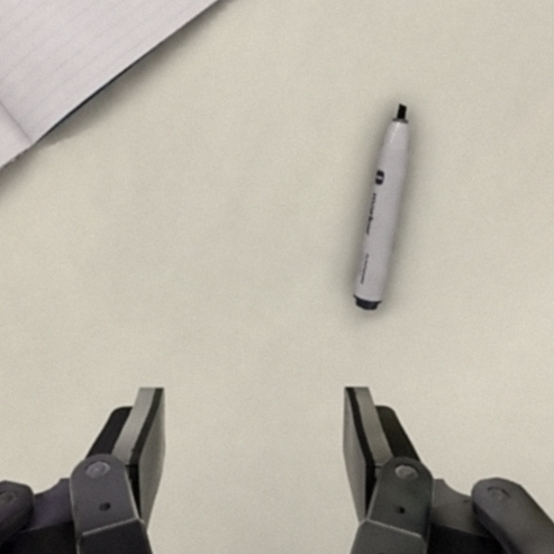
The point at (50, 393) — depth, in cm?
Answer: 37.8
distance camera the point at (366, 93)
Use cm.
Answer: 31.5
The point at (489, 375) or the point at (534, 124), which one's closer?
Answer: point at (534, 124)
Tell me the distance from the viewpoint to the white marker at (375, 273). Use cm.
Answer: 33.2
Along the viewing direction, how far away is the point at (97, 176), in cm?
Answer: 33.2
Need depth of the point at (439, 343) from the camera. Use cm.
Answer: 36.6
